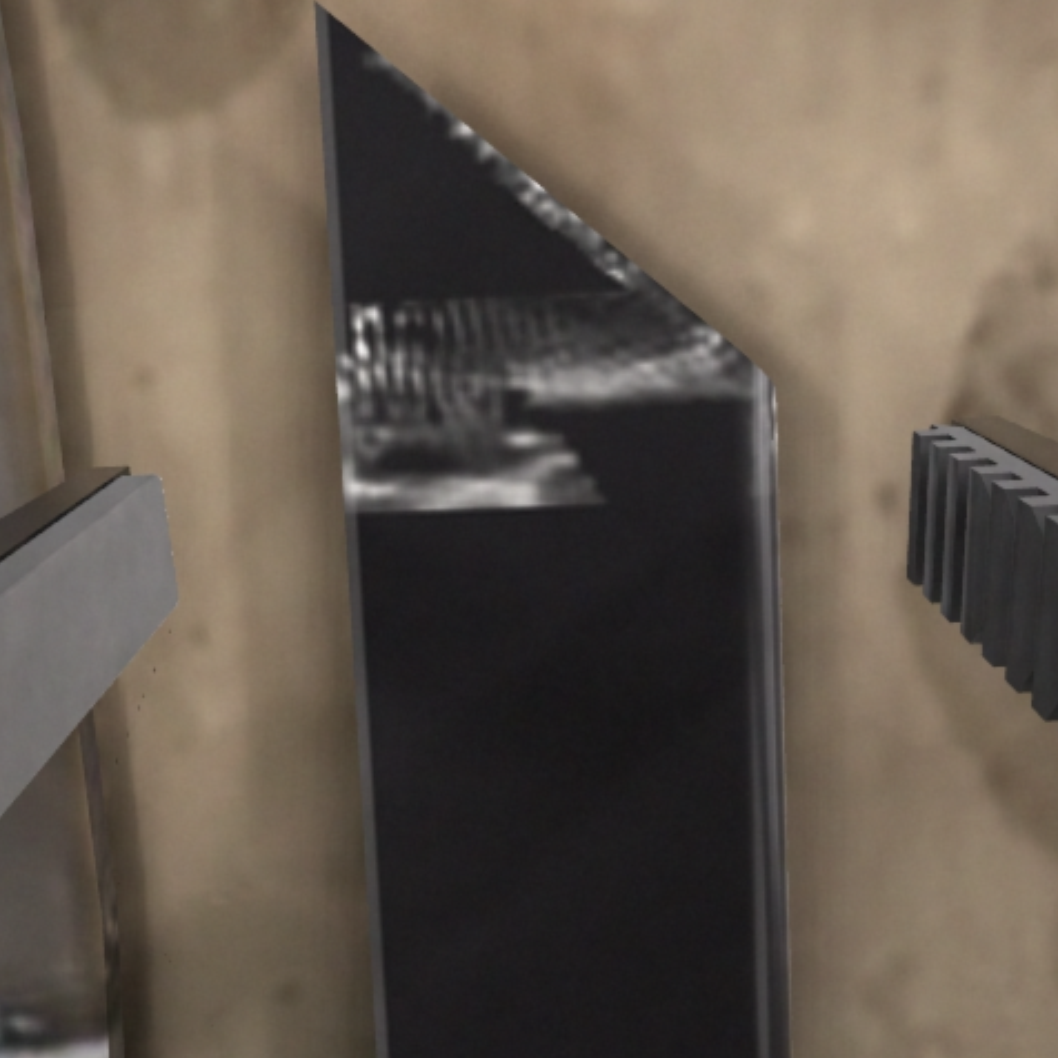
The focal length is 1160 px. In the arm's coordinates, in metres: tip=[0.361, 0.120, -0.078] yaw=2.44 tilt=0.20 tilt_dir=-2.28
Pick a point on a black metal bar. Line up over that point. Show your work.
Black metal bar: at (503, 692)
Spot straight below the gripper: (535, 506)
Error right in the picture ~ -0.004 m
Error up in the picture ~ -0.018 m
Picture right, in the arm's axes = (cos(yaw), sin(yaw)) = (cos(2.44), sin(2.44)) = (-0.764, 0.645)
Picture up, in the arm's axes = (-sin(yaw), cos(yaw)) = (-0.645, -0.764)
Move = error right * picture right + error up * picture up = -0.004 * (-0.764, 0.645) + (-0.018) * (-0.645, -0.764) = (0.015, 0.011) m
Goal = tip + move = (0.361, 0.120) + (0.015, 0.011) = (0.376, 0.131) m
Distance to move = sqrt(0.015**2 + 0.011**2) = 0.019 m
Lined up before moving (within 0.02 m)? 0.019 < 0.02, so yes
